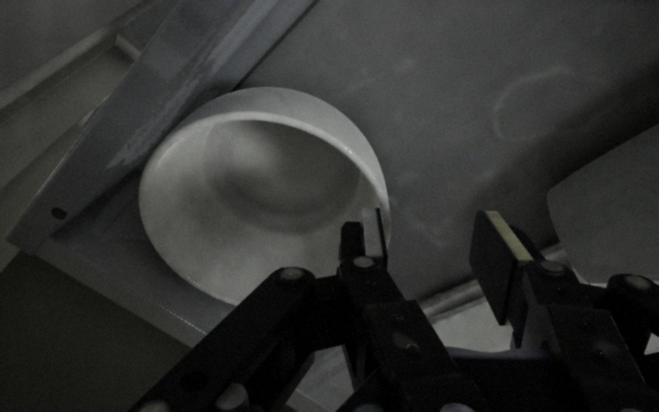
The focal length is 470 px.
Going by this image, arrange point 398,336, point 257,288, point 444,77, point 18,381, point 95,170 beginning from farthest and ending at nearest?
point 18,381 > point 444,77 > point 95,170 > point 257,288 > point 398,336

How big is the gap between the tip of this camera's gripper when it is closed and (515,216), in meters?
0.096

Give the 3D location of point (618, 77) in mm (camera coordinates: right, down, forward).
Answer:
(120, -53, 195)

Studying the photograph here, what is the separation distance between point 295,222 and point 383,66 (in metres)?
0.089

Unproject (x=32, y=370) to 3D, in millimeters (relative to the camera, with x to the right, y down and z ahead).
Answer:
(-402, 222, 633)

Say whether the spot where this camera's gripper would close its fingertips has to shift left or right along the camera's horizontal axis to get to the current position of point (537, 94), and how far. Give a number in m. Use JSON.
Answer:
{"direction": "right", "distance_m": 0.056}

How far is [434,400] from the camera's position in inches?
2.80

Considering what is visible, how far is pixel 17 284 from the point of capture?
68.1 cm

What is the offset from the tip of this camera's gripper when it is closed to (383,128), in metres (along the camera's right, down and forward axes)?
(-0.009, -0.046, 0.050)

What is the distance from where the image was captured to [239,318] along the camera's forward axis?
0.100 metres

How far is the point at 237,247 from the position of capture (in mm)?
227

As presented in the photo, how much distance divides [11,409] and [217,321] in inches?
21.72

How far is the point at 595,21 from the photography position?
0.182 m

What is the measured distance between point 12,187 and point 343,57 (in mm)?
146

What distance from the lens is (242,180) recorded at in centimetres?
23.2

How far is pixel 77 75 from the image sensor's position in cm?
23.4

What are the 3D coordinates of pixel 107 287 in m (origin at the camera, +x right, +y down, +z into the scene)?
(-0.092, 0.034, 0.195)

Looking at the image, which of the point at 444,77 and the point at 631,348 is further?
the point at 444,77

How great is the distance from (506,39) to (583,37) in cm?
2.9

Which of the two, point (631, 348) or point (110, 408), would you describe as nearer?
point (631, 348)

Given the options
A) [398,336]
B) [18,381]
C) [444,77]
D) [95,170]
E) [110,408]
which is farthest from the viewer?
[110,408]

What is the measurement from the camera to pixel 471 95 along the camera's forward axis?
0.204 m

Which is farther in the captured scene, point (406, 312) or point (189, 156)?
point (189, 156)

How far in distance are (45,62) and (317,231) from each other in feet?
0.453

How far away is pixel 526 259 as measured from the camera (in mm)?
128

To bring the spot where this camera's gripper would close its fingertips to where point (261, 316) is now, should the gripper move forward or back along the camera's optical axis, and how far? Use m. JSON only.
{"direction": "back", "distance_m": 0.066}
